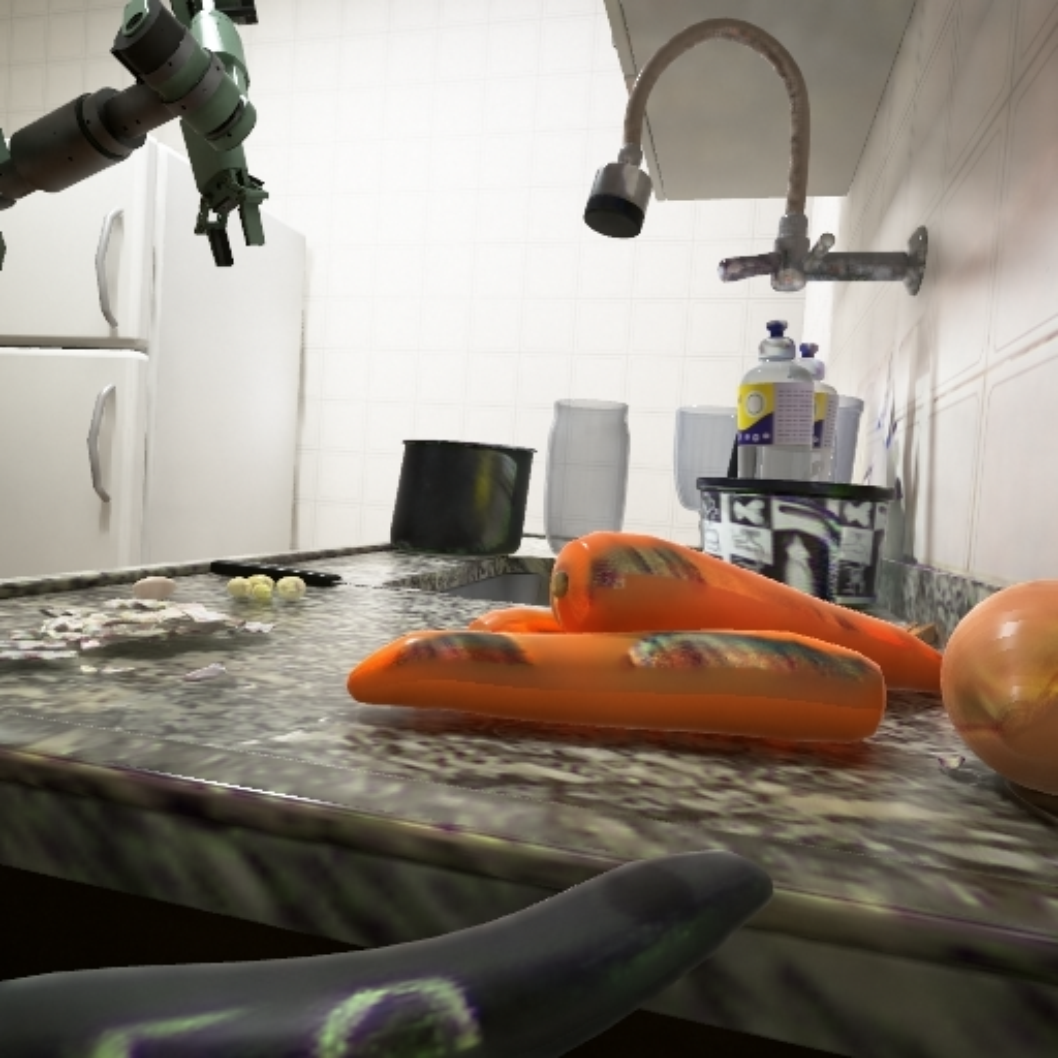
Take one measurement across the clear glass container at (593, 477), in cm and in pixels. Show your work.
Actual size: about 9.9 cm
Opposite edges: (545, 477), (627, 477)
Size in pixels = 627 - 545 = 82 px
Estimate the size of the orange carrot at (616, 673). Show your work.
Actual size: about 16.4 cm
Opposite edges: (370, 655), (886, 693)
Size in pixels = sqrt((886 - 370)^2 + (693 - 655)^2) = 517 px
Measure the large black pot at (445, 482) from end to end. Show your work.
Actual size: about 14.7 cm
Opposite edges: (397, 491), (526, 506)
Size in pixels = sqrt((526 - 397)^2 + (506 - 491)^2) = 130 px
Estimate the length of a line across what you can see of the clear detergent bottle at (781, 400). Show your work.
Actual size: about 6.0 cm
Opposite edges: (738, 400), (813, 400)
Size in pixels = 813 - 738 = 75 px
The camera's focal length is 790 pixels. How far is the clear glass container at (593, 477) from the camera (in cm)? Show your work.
Depth = focal length * actual size / size in pixels = 790 * 9.9 / 82 = 95.4 cm
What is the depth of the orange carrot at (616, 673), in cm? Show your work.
Depth = focal length * actual size / size in pixels = 790 * 16.4 / 517 = 25.1 cm
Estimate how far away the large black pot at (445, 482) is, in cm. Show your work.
Depth = focal length * actual size / size in pixels = 790 * 14.7 / 130 = 89.3 cm
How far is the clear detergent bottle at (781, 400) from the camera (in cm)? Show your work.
Depth = focal length * actual size / size in pixels = 790 * 6.0 / 75 = 63.2 cm
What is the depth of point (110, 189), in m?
1.72
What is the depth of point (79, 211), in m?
1.75
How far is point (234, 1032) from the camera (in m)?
0.09
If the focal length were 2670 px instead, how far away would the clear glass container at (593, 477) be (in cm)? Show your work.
Depth = focal length * actual size / size in pixels = 2670 * 9.9 / 82 = 322.4 cm
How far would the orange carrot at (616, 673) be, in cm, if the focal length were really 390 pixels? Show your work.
Depth = focal length * actual size / size in pixels = 390 * 16.4 / 517 = 12.4 cm
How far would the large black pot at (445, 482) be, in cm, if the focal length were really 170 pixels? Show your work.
Depth = focal length * actual size / size in pixels = 170 * 14.7 / 130 = 19.2 cm
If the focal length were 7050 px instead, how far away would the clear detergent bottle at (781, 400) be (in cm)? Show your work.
Depth = focal length * actual size / size in pixels = 7050 * 6.0 / 75 = 564.0 cm
